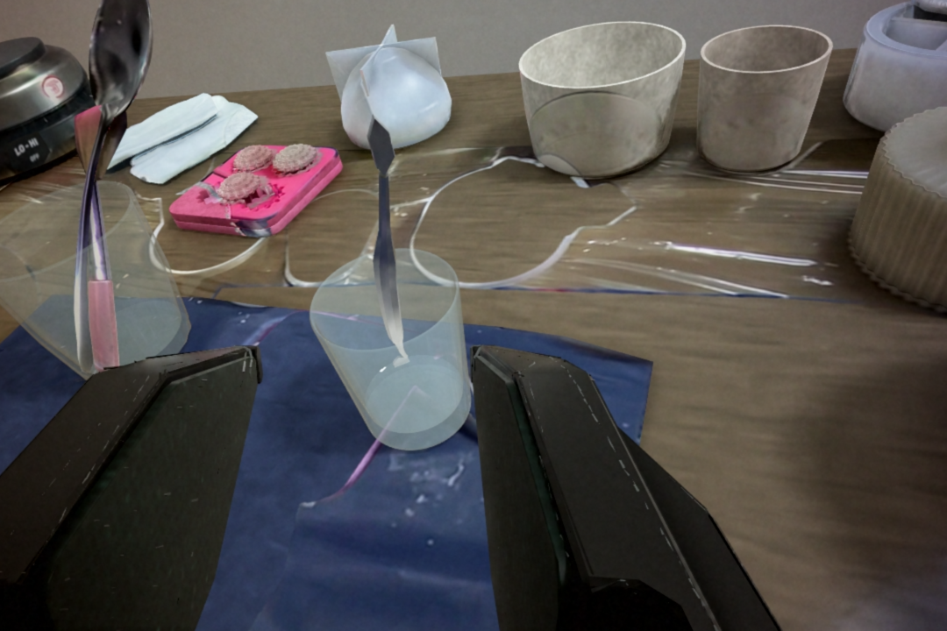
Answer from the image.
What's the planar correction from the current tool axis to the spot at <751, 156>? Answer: Right 17.7 centimetres, then down 1.5 centimetres
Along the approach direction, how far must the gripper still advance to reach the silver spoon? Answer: Around 22.2 centimetres
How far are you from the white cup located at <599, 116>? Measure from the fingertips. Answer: Around 26.7 centimetres
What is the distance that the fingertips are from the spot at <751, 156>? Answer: Around 29.4 centimetres
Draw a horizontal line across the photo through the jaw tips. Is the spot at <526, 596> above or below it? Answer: Below
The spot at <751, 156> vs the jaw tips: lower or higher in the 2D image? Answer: Higher
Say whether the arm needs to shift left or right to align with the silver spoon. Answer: Left
